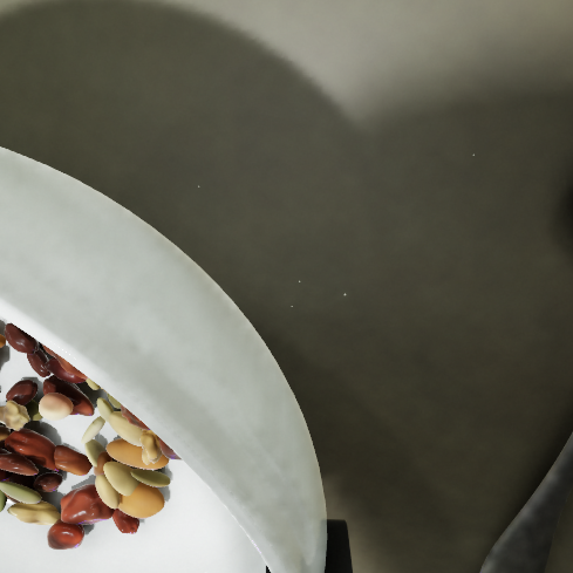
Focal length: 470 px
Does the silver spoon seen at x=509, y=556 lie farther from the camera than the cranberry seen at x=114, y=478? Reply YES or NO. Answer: YES
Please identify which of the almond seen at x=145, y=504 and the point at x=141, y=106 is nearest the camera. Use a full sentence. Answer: In the comparison between the almond seen at x=145, y=504 and the point at x=141, y=106, the closer to the camera is the point at x=141, y=106.
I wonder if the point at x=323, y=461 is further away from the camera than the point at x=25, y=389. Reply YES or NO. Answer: YES
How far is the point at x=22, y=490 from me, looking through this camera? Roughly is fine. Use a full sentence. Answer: From the lens, the point at x=22, y=490 is about 14 cm away.
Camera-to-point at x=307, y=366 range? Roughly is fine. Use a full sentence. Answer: The point at x=307, y=366 sits 14 cm from the camera.
